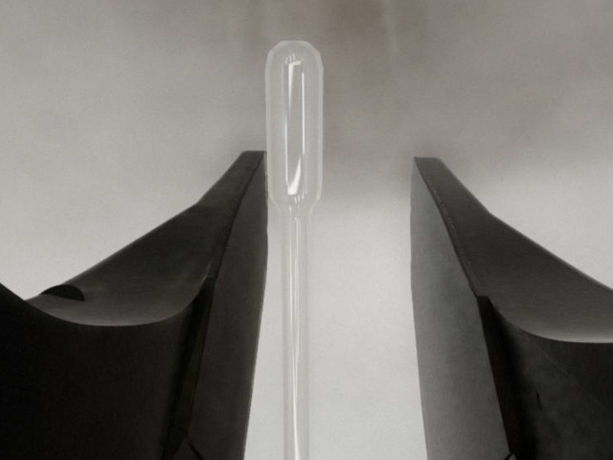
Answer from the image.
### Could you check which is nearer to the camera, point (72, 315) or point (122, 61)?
point (72, 315)

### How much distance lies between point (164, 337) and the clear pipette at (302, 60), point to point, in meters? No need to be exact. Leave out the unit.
0.10

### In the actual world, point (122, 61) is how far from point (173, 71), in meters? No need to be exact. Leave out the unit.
0.01

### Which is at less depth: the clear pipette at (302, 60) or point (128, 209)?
clear pipette at (302, 60)

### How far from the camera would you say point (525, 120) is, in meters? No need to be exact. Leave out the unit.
0.17

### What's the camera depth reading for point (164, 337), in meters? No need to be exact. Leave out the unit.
0.07

